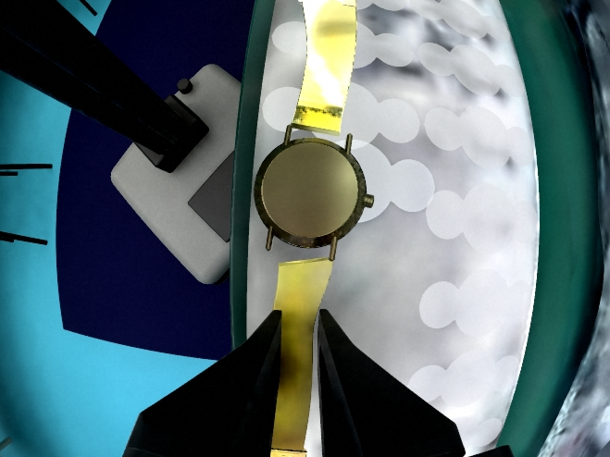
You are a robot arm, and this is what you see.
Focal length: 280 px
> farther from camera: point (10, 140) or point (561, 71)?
point (10, 140)
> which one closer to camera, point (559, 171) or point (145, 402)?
point (559, 171)
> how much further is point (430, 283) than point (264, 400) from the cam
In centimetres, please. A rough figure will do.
approx. 4 cm
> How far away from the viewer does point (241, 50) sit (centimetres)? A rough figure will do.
approx. 87 cm
